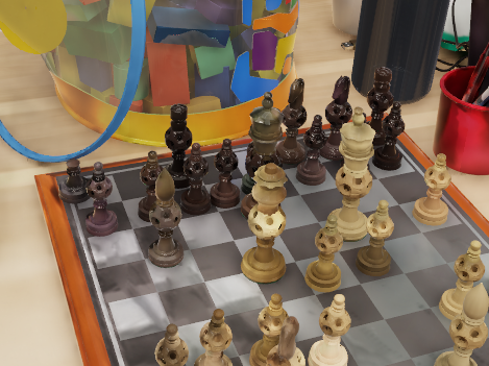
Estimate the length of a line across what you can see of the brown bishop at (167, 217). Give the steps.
Actual span ≈ 2.5 cm
Edge pixels: (149, 217), (181, 217)
Apparent span = 181 − 149 = 32 px
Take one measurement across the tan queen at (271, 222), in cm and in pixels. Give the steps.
Actual span ≈ 2.9 cm
Edge pixels: (248, 222), (285, 223)
Apparent span = √((285 − 248)² + (223 − 222)²) = 37 px
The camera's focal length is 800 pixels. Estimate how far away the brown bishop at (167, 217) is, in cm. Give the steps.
Distance = focal length × actual span ÷ apparent span = 800 × 2.5 ÷ 32 = 62.5 cm
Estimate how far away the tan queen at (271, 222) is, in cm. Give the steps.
Distance = focal length × actual span ÷ apparent span = 800 × 2.9 ÷ 37 = 62.7 cm
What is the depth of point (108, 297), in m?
0.63
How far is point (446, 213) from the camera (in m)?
0.70
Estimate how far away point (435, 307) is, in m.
0.62
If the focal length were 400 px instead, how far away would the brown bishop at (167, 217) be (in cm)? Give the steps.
Distance = focal length × actual span ÷ apparent span = 400 × 2.5 ÷ 32 = 31.2 cm
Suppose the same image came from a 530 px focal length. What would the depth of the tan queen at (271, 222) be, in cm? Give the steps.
Distance = focal length × actual span ÷ apparent span = 530 × 2.9 ÷ 37 = 41.5 cm
